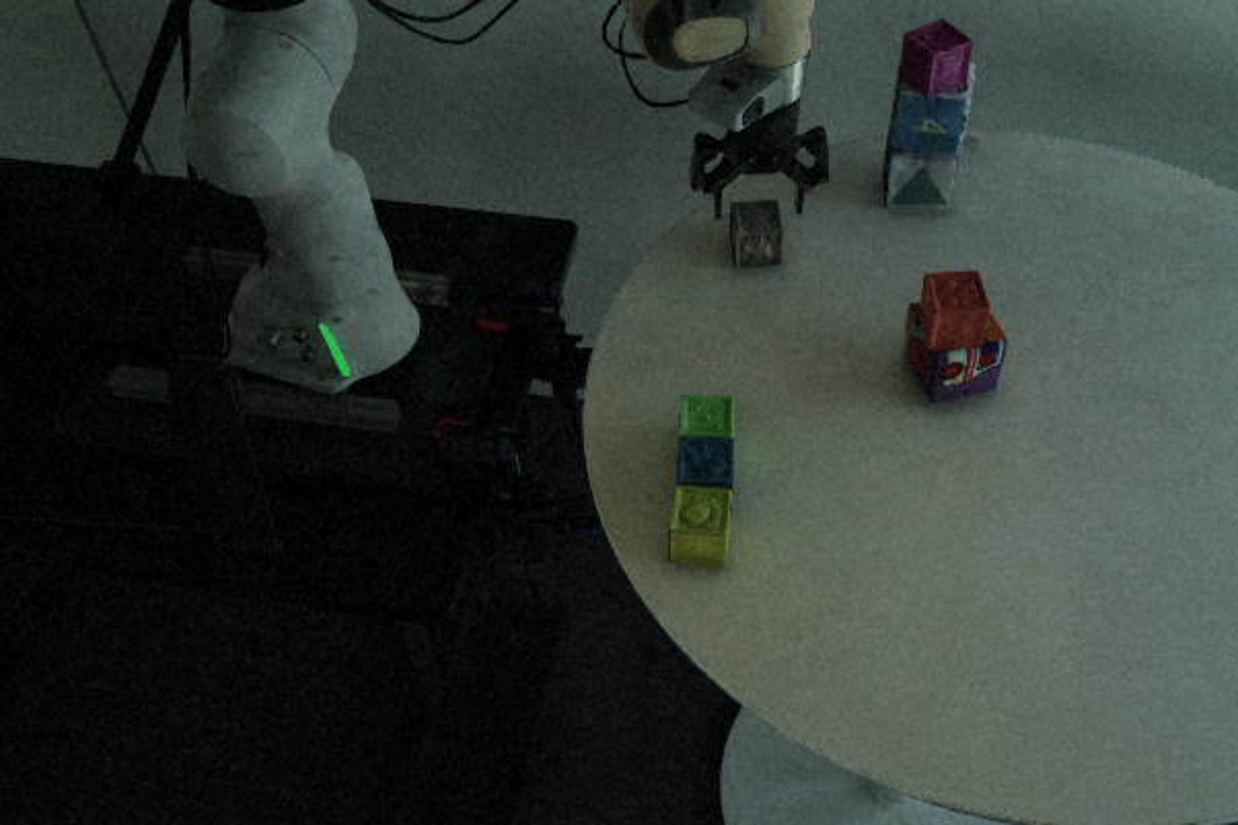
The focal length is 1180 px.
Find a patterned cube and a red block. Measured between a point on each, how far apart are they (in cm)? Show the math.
Patterned cube: pixel (909, 114), depth ~ 133.1 cm
Red block: pixel (944, 309), depth ~ 114.2 cm
Difference across the image ~ 24.2 cm
Depth difference = 133.1 - 114.2 = 18.9 cm
Straight-line distance = sqrt(difference across the image**2 + depth difference**2) = sqrt(24.2**2 + 18.9**2) = 30.7 cm
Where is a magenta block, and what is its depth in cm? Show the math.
Location: (940, 42)
Edges: (930, 98), (940, 18)
Apparent size = sqrt((940 - 930)**2 + (98 - 18)**2) = 81 px
Actual size ~ 8.9 cm
Distance from the camera = focal length * actual size / apparent size = 1180 * 8.9 / 81 = 129.7 cm
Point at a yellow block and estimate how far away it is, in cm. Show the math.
Location: (708, 517)
Edges: (695, 565), (702, 487)
Apparent size = sqrt((702 - 695)**2 + (565 - 487)**2) = 78 px
Actual size ~ 7.5 cm
Distance from the camera = focal length * actual size / apparent size = 1180 * 7.5 / 78 = 113.5 cm
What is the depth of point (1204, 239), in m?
1.385
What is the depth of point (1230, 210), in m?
1.415
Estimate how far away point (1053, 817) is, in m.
0.965
